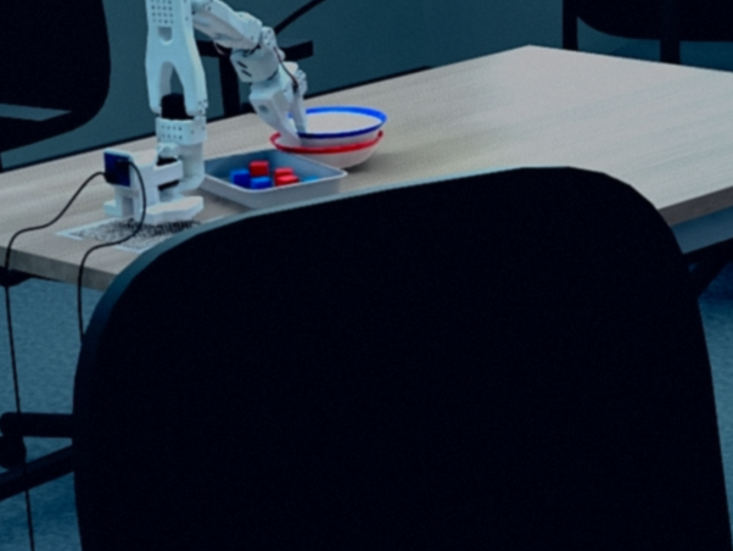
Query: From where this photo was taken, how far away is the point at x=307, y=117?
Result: around 3.63 m
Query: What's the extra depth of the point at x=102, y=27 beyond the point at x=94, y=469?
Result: around 3.02 m
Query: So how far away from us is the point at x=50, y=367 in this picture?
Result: around 5.39 m
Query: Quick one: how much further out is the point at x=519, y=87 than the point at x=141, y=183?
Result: around 0.77 m
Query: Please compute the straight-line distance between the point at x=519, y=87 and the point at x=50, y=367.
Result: around 1.67 m
